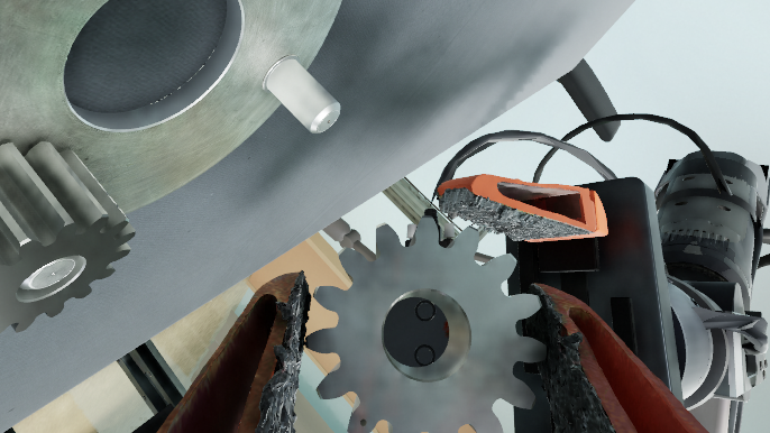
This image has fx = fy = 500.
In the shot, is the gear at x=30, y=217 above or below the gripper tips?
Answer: Above.
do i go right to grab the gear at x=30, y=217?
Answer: No.
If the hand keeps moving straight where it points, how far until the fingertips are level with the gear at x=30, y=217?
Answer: About 0.009 m.
